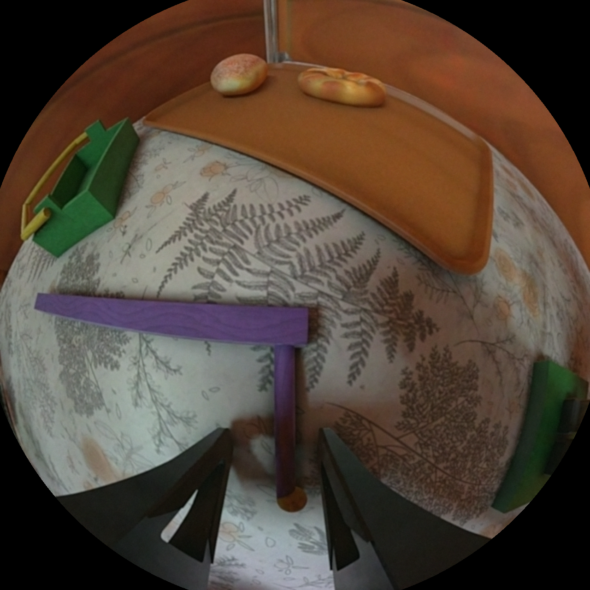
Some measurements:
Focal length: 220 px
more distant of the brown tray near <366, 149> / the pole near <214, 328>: brown tray
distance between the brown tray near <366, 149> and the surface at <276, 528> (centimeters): 24
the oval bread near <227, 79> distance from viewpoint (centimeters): 14
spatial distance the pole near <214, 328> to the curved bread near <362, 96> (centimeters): 24
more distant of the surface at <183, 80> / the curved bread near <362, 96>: surface at <183, 80>
